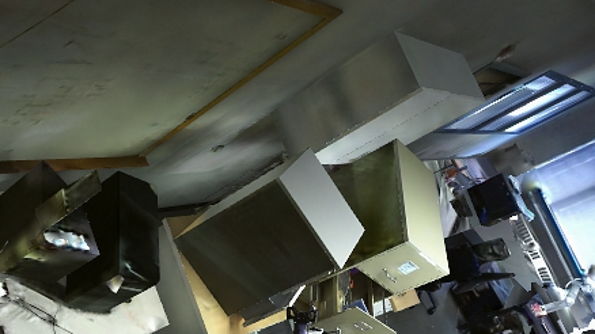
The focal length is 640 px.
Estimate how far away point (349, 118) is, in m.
3.02
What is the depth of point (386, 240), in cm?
324.8
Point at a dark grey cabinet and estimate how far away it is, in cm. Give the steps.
Position in the image: (269, 250)
Opposite edges: (206, 286), (342, 196)
Span in pixels = sqrt((342 - 206)^2 + (286 - 196)^2) = 163 px
Real span ≈ 76.5 cm
Depth = focal length * real span / span in pixels = 640 * 76.5 / 163 = 300.4 cm
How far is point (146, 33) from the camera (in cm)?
198.2
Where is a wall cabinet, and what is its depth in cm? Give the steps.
Position in the image: (413, 126)
Opposite edges: (349, 162), (472, 96)
Span in pixels = sqrt((472 - 349)^2 + (162 - 96)^2) = 140 px
Real span ≈ 76.5 cm
Depth = focal length * real span / span in pixels = 640 * 76.5 / 140 = 349.7 cm
